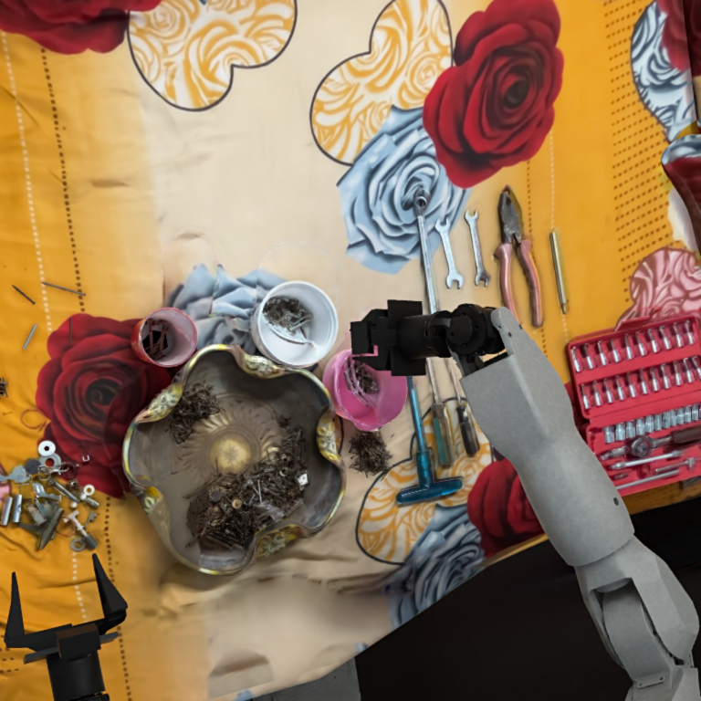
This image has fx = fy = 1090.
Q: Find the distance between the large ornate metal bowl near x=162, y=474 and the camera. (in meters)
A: ~1.49 m
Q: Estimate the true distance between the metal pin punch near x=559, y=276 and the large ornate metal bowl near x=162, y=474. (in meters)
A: ~0.68 m
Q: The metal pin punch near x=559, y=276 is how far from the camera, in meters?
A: ~1.70 m
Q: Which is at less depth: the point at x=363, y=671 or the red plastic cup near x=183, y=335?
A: The red plastic cup near x=183, y=335
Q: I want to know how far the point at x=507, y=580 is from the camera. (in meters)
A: ~2.27 m
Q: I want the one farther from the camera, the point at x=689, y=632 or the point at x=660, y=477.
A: The point at x=660, y=477
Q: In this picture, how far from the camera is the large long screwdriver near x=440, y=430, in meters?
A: ~1.63 m
